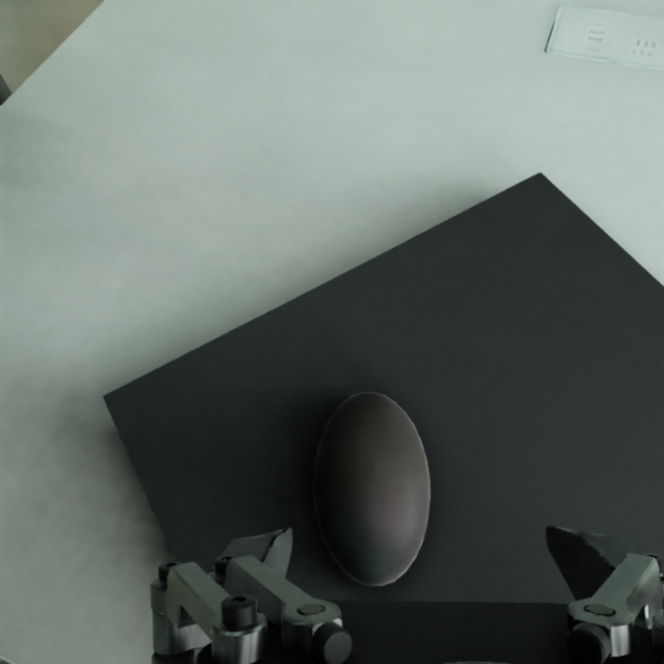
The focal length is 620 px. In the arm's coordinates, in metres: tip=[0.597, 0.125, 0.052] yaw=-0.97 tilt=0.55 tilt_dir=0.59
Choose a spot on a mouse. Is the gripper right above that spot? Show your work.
Mouse: pixel (371, 477)
Where the gripper would land: (407, 583)
Error right in the image ≈ -0.016 m
Error up in the image ≈ 0.041 m
Image right, in the arm's axes = (cos(yaw), sin(yaw)) = (cos(-0.97), sin(-0.97)) = (0.565, -0.825)
Image up, in the arm's axes = (-sin(yaw), cos(yaw)) = (0.825, 0.565)
Move = error right × image right + error up × image up = -0.016 × (0.565, -0.825) + 0.041 × (0.825, 0.565) = (0.025, 0.036) m
New position = tip + move = (0.597, 0.125) + (0.025, 0.036) = (0.622, 0.161) m
Distance to move = √(0.025² + 0.036²) = 0.044 m
Lined up (within 0.02 m)? 0.044 ≥ 0.02, so no
